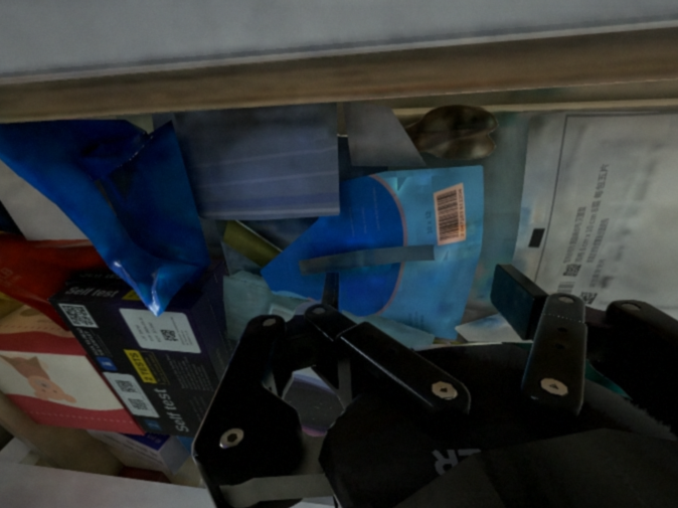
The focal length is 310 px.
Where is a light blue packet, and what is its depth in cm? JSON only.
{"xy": [397, 255], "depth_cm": 17.1}
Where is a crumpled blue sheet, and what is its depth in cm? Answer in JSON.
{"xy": [160, 244], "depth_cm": 21.7}
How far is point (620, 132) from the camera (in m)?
0.14
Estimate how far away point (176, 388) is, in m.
0.26
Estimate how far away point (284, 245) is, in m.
0.22
